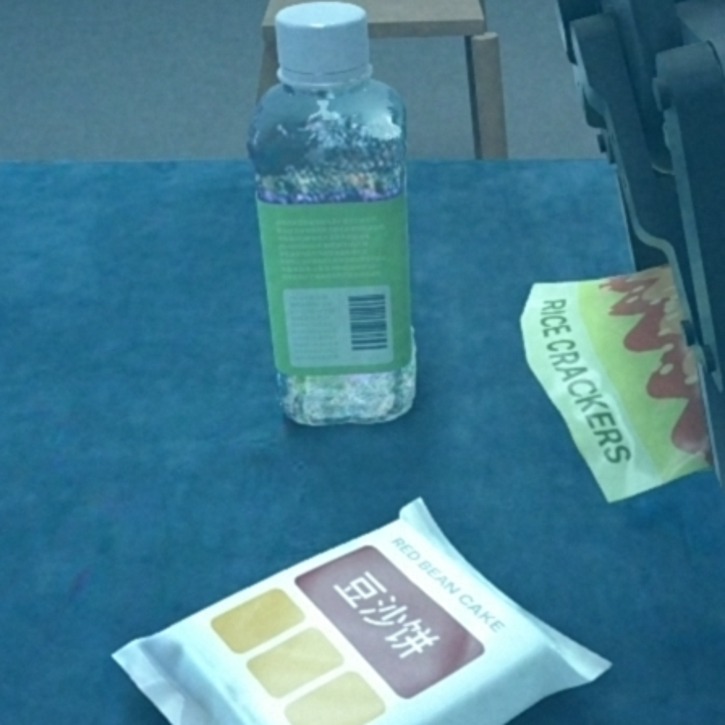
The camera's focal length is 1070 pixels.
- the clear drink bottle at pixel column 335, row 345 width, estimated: 5.5 centimetres
